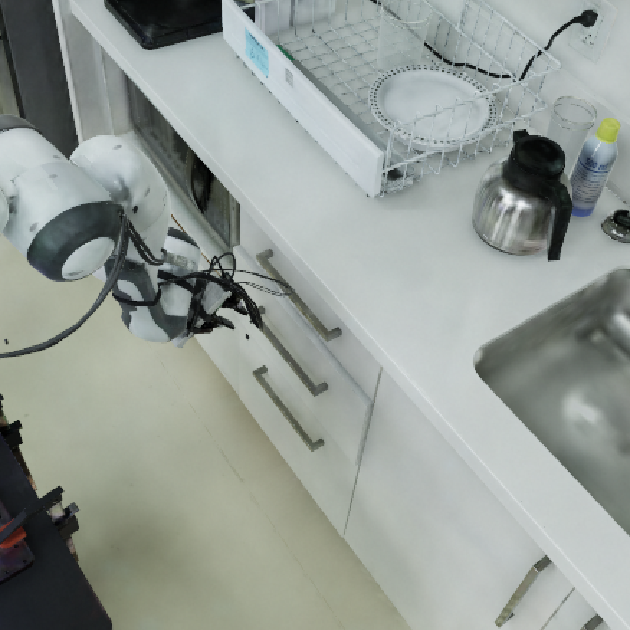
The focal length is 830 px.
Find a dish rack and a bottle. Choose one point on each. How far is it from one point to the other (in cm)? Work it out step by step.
Dish rack: pixel (355, 148), depth ~ 147.2 cm
Bottle: pixel (603, 157), depth ~ 147.1 cm
Gap in the image plane ~ 43.7 cm
Depth gap = 147.2 - 147.1 = 0.1 cm
Distance = sqrt(gap in the image plane**2 + depth gap**2) = sqrt(43.7**2 + 0.1**2) = 43.7 cm
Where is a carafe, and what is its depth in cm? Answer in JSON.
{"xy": [512, 197], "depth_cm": 141.2}
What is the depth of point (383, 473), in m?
1.584
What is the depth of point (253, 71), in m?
1.704
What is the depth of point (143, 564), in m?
1.898
